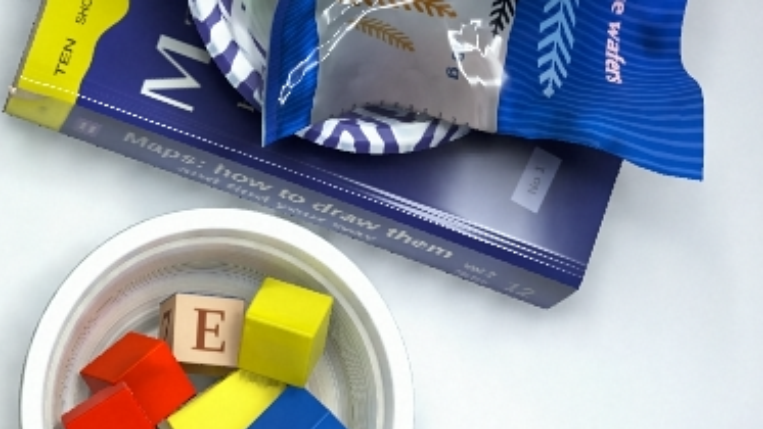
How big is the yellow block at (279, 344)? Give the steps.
True size ≈ 3.8 cm
Opposite edges: (270, 377), (298, 286)
Size in pixels = √((298 − 270)² + (377 − 286)²) = 95 px
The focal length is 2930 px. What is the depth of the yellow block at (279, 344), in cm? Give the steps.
Depth = focal length × true size / size in pixels = 2930 × 3.8 / 95 = 117.2 cm
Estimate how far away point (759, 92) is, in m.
1.247
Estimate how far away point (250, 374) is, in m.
1.169
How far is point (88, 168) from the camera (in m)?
1.197
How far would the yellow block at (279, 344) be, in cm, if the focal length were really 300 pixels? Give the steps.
Depth = focal length × true size / size in pixels = 300 × 3.8 / 95 = 12.0 cm
